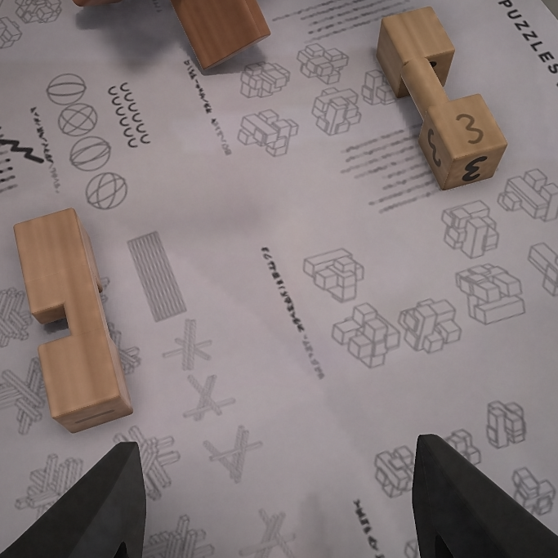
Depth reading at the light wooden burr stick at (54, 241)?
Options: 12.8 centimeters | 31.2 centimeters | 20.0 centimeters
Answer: 20.0 centimeters
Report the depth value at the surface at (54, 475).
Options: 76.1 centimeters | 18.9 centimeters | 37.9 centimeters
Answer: 18.9 centimeters
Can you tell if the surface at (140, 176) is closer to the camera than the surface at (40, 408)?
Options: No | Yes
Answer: No
